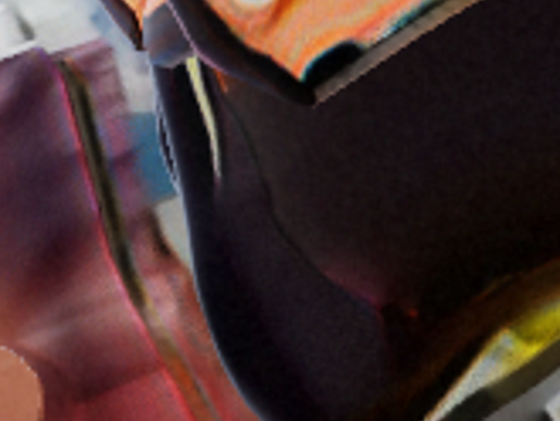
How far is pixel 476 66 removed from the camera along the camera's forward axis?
56.7 centimetres

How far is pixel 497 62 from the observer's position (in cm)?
56.5

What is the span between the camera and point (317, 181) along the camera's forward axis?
55.6 cm

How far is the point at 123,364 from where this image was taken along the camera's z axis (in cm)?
62.6

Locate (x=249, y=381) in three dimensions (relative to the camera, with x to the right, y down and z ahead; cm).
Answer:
(-0.9, 5.0, 53.2)

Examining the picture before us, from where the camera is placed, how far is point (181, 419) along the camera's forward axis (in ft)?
1.99

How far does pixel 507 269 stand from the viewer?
19.91 inches

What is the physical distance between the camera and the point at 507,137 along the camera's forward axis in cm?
53.9

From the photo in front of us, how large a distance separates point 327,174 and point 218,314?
0.180 ft

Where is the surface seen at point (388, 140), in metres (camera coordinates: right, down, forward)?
(0.033, -0.021, 0.555)

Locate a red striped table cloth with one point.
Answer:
(39,283)

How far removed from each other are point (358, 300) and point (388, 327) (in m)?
0.01

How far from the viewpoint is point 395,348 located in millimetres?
513
